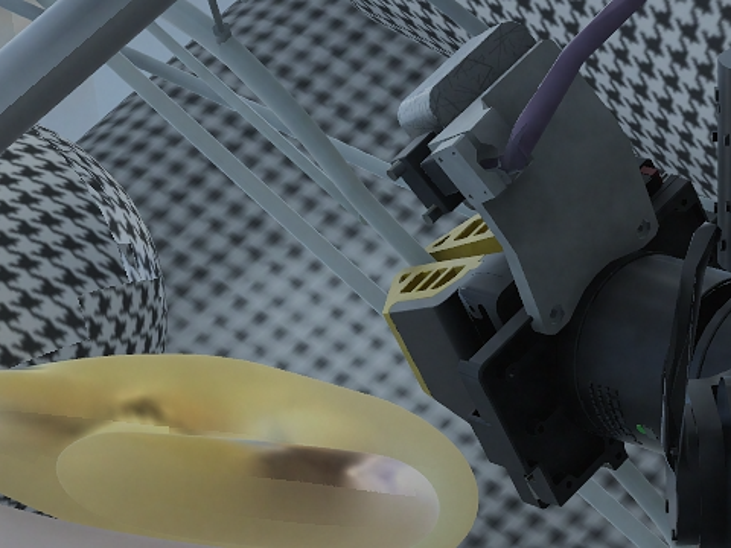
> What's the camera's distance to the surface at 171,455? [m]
approximately 1.72 m
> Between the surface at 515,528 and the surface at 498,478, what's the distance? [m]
approximately 0.03 m
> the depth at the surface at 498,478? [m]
approximately 1.99 m
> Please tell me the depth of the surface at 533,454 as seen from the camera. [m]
approximately 1.05 m
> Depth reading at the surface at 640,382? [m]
approximately 1.02 m
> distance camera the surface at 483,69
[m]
approximately 1.03 m
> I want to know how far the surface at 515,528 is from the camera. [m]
approximately 1.97 m
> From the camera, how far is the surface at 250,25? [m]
approximately 2.20 m
